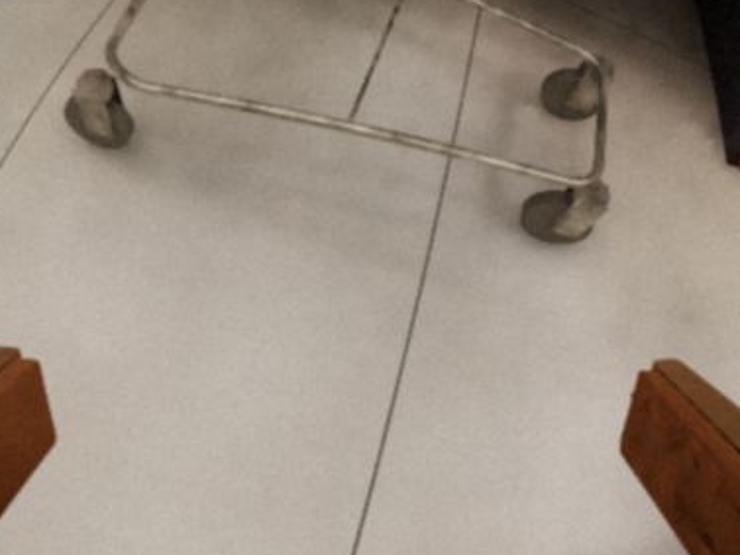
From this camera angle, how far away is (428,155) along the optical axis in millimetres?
779

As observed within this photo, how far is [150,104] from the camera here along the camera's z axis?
732mm

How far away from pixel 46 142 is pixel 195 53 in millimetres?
258

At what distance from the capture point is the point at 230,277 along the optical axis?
66.4 centimetres

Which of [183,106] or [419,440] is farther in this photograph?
[183,106]

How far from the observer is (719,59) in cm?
98.0

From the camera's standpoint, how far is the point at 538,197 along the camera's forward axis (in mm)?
692

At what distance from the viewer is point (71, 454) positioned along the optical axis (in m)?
0.553

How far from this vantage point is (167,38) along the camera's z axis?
781mm

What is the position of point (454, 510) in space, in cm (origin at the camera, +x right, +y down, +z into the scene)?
(9.7, 26.8, 60.9)

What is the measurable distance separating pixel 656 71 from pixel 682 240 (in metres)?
0.377

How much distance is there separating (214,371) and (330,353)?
0.135m

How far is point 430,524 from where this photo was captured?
0.599m

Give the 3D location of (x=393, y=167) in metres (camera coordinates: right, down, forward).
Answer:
(0.032, -0.149, 0.761)

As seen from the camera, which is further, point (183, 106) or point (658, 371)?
point (183, 106)

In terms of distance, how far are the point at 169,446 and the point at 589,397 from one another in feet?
1.695

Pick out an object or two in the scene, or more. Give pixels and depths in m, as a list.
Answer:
- wire basket trolley (568,210): 0.669 m
